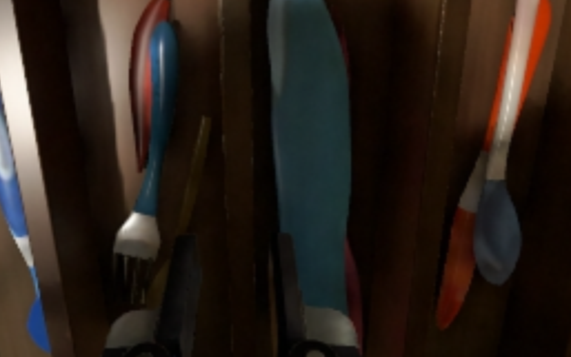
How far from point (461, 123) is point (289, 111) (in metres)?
0.080

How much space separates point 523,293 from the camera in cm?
23.4

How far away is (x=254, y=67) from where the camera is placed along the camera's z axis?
0.187m

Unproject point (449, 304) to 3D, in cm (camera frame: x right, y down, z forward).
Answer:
(7.2, 5.6, 21.9)

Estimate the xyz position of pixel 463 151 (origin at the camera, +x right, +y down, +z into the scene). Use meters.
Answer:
(0.077, -0.013, 0.214)

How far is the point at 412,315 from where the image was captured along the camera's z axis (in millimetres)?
190

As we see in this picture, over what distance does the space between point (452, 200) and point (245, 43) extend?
12.9cm

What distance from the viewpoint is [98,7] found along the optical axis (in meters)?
0.170

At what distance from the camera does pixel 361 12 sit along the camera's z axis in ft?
0.608

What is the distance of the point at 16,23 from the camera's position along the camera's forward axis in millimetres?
133

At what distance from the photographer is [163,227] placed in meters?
0.206

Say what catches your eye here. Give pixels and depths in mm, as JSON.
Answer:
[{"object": "orange utensil", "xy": [456, 280], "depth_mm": 216}, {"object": "blue plastic knife", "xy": [314, 100], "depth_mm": 177}, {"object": "spoon", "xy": [503, 249], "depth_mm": 210}]

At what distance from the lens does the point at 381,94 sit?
199 mm
